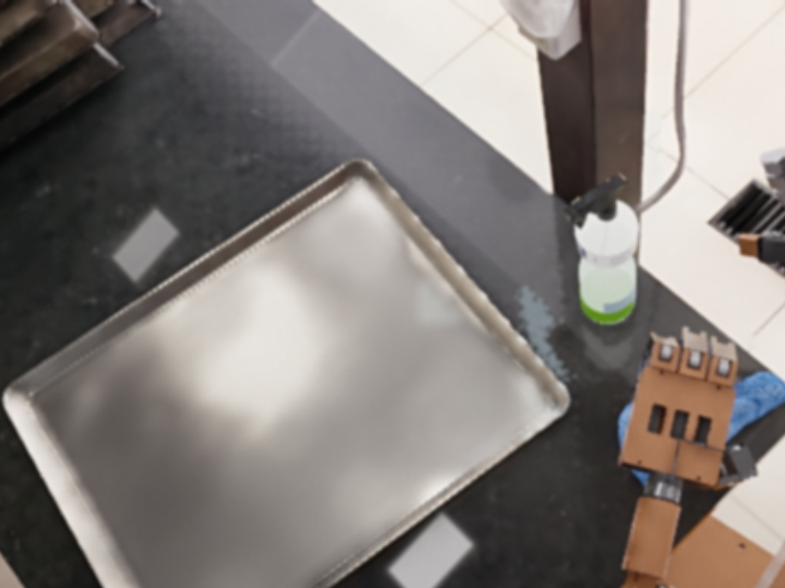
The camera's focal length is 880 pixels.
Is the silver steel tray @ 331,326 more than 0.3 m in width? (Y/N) Y
